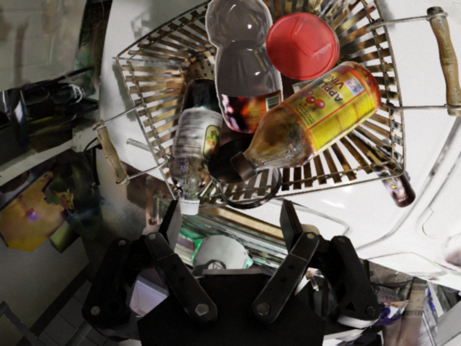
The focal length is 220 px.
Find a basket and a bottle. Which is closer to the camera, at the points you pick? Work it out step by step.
Basket: pixel (446, 61), depth ≈ 11.0 cm
Bottle: pixel (186, 174), depth ≈ 27.6 cm
Comparison: 11.0 < 27.6
Closer to the camera: basket
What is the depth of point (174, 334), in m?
0.072
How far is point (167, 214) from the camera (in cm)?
14.3
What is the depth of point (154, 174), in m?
0.533
